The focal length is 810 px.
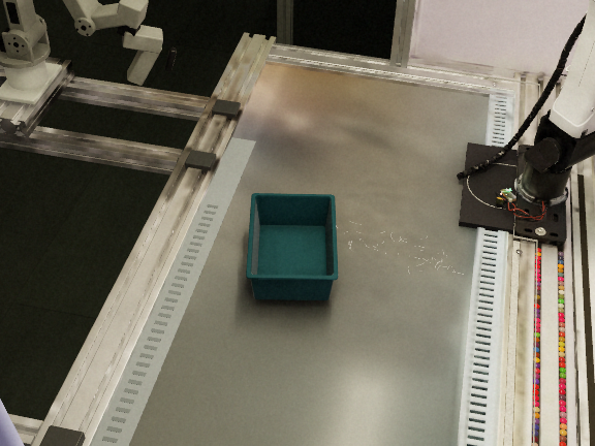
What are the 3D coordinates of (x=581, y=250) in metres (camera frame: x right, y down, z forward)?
(0.395, 0.038, 1.114)

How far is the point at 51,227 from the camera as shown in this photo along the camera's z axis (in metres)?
2.175

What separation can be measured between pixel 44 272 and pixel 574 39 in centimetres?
148.2

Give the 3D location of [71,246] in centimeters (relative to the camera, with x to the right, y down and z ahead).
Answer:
(-58.5, 6.0, 212.8)

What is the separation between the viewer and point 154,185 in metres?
2.304

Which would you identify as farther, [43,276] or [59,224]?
[59,224]

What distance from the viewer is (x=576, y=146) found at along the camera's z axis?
1022 millimetres

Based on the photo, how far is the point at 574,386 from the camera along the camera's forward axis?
93.2 centimetres

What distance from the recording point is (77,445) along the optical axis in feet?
2.812

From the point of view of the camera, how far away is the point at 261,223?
1095 millimetres

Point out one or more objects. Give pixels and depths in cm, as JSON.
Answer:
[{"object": "teal bin", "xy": [302, 246], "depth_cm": 107.2}]

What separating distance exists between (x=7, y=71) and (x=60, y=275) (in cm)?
91.6

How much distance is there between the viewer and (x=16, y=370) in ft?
6.065

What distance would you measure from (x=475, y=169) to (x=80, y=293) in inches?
46.36

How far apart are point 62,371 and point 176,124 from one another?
929 mm

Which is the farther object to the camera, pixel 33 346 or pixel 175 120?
pixel 175 120

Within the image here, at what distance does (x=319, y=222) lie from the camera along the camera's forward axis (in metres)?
1.094

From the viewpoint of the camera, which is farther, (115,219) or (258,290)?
(115,219)
